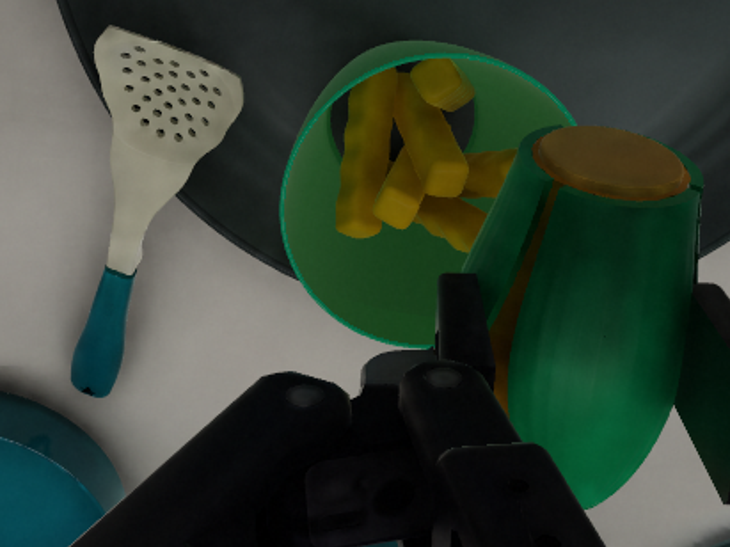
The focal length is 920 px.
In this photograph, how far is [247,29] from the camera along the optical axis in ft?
0.913

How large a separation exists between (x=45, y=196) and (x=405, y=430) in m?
0.220

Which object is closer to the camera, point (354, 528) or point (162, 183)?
point (354, 528)

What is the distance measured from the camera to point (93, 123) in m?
0.296

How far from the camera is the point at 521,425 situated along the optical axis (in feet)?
0.531

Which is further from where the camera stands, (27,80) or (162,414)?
(162,414)

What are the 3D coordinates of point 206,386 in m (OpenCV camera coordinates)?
(-0.059, 0.042, 0.343)

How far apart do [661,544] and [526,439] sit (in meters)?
0.264

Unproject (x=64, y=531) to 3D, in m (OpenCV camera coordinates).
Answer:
(-0.118, 0.101, 0.363)

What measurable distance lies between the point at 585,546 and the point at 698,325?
3.01 inches

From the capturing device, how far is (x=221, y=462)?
0.344 feet

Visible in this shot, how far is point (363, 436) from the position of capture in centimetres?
12.0

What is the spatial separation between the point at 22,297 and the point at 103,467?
7.1 centimetres

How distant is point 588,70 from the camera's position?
292mm

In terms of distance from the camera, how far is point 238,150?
11.44 inches

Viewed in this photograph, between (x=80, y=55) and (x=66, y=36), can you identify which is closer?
(x=80, y=55)

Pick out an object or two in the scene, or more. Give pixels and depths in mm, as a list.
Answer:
- spatula (167, 167): 263 mm
- toy fry (459, 91): 245 mm

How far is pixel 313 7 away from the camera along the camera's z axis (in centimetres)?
27.7
